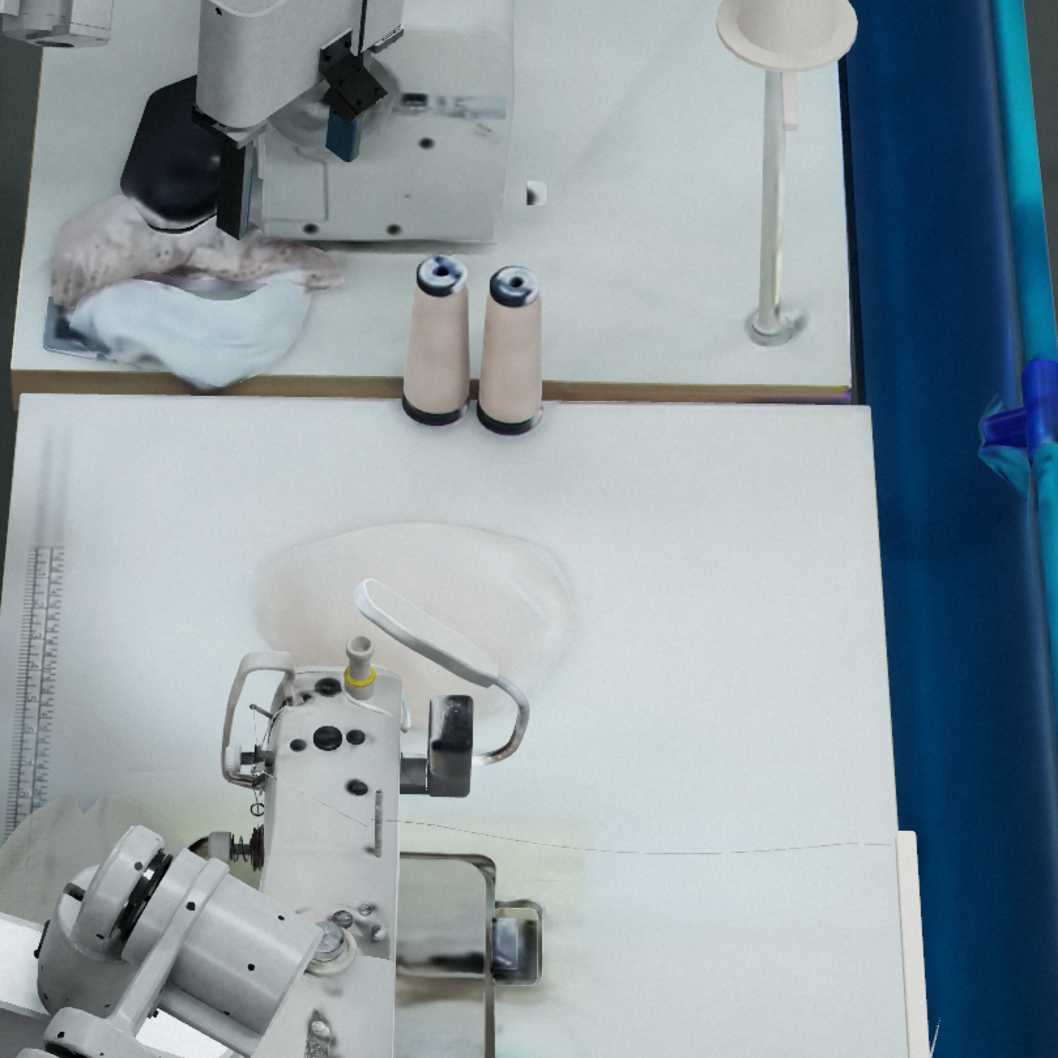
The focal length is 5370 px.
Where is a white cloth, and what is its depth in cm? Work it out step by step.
Location: (252, 332)
Edges: (70, 329), (298, 335)
Size in pixels = √((298 - 70)² + (335 - 329)²) = 228 px
Actual size ≈ 14.8 cm
Depth = focal length · actual size / size in pixels = 5370 · 14.8 / 228 = 348.6 cm
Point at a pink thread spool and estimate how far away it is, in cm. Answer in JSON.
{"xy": [430, 336], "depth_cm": 337.4}
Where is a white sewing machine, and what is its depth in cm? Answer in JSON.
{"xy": [374, 955], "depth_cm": 284.8}
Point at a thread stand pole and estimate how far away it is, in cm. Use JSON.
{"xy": [766, 335], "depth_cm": 346.9}
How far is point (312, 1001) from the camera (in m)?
2.83
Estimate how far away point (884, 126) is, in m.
3.94
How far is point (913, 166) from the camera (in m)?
3.89
